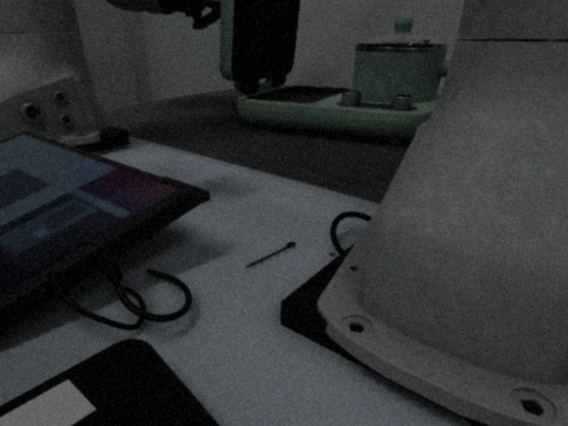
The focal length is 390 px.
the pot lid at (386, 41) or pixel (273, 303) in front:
pixel (273, 303)
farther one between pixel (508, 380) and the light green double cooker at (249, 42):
the light green double cooker at (249, 42)
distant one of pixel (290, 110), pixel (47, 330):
pixel (290, 110)
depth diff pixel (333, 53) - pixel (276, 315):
1.029 m
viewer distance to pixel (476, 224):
0.177 m
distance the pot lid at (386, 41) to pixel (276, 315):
0.603 m
